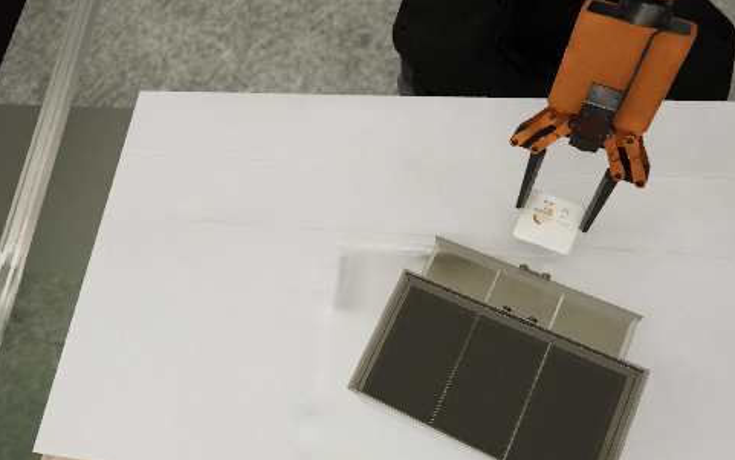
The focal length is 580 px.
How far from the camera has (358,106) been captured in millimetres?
760

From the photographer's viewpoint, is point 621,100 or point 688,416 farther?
point 688,416

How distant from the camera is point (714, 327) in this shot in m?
0.605

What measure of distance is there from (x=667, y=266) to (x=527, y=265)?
143 mm

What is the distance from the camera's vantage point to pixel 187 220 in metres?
0.725

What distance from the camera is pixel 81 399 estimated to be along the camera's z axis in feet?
2.132

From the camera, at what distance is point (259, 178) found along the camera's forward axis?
0.736 m

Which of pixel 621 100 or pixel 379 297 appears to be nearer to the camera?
pixel 621 100

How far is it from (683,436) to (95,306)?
66.6 cm

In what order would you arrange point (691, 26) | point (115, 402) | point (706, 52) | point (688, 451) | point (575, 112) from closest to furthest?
point (691, 26), point (575, 112), point (688, 451), point (115, 402), point (706, 52)

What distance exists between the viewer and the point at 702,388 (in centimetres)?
58.3

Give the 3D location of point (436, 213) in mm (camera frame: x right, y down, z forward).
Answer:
(80, -19, 689)

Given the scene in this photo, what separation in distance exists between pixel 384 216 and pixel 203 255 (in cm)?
22.8

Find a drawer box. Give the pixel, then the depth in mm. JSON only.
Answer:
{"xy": [526, 413], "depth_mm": 497}

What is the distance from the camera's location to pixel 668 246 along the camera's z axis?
64.2cm

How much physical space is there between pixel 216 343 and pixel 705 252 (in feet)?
1.797

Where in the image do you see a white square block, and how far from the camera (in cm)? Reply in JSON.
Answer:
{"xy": [537, 223], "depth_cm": 59.0}

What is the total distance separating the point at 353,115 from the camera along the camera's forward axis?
0.755m

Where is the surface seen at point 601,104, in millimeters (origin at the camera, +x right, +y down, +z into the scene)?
(192, -103, 491)
